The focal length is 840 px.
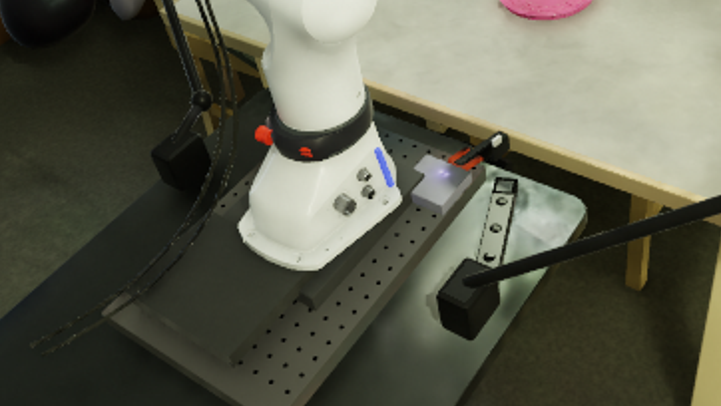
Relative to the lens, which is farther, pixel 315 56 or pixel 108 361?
pixel 108 361

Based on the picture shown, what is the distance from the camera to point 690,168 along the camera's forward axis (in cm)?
109.0

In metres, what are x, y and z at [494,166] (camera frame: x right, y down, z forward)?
(0.192, -0.053, 1.190)

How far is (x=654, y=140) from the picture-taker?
1.136m

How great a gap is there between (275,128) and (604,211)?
1.252 metres

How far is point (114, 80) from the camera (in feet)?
9.142

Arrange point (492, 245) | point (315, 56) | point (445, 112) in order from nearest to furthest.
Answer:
point (315, 56) → point (492, 245) → point (445, 112)

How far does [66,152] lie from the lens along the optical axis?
2569 mm

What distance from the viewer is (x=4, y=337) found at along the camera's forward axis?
1135 mm

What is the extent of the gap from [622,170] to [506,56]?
0.304 meters

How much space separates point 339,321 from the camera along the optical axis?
3.356 feet

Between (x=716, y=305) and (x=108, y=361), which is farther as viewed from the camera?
(x=716, y=305)

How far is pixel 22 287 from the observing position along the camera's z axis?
7.269 feet

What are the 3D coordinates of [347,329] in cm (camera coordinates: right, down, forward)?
(-1.5, 14.9, 101.3)

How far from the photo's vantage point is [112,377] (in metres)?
1.061

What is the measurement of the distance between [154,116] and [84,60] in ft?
1.554

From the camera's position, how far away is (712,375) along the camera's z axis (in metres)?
1.451

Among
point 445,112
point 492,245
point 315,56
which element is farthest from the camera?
point 445,112

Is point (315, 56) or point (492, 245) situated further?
point (492, 245)

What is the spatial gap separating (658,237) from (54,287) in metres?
1.364

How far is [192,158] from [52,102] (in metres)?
1.708

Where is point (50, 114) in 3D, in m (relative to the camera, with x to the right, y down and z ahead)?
(-0.987, -0.286, 2.716)

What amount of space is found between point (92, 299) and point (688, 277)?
4.292 ft
